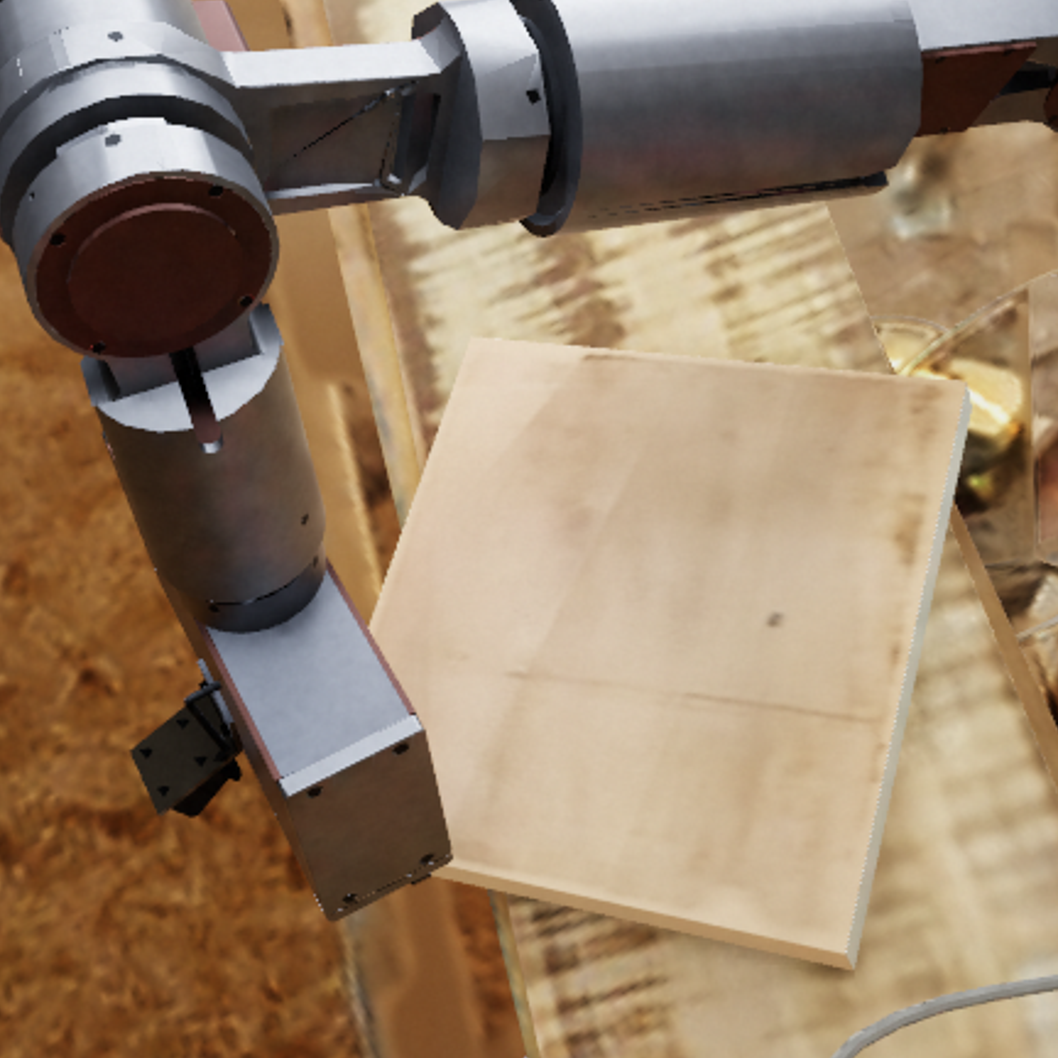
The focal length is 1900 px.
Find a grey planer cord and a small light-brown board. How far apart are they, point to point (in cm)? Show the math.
Grey planer cord: at (1020, 990), depth ~ 56.8 cm
Small light-brown board: at (652, 713), depth ~ 67.3 cm
Offset across the image ~ 11.9 cm
Depth offset = 67.3 - 56.8 = 10.5 cm
Straight-line distance = sqrt(offset across the image**2 + depth offset**2) = sqrt(11.9**2 + 10.5**2) = 15.9 cm
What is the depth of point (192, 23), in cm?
49.7
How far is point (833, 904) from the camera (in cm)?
61.7
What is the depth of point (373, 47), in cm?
50.0
